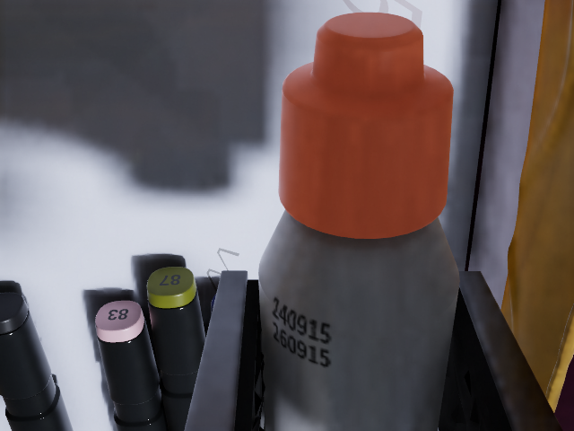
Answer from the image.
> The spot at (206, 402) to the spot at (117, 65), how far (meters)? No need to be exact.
Around 0.09m, point to point.
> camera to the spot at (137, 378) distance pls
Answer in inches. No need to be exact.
It's about 7in away.
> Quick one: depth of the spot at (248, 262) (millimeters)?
Its depth is about 180mm.
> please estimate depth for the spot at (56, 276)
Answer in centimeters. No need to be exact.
I'd estimate 18cm.
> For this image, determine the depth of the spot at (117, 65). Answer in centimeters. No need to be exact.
Around 15cm.
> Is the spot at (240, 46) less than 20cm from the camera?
Yes.
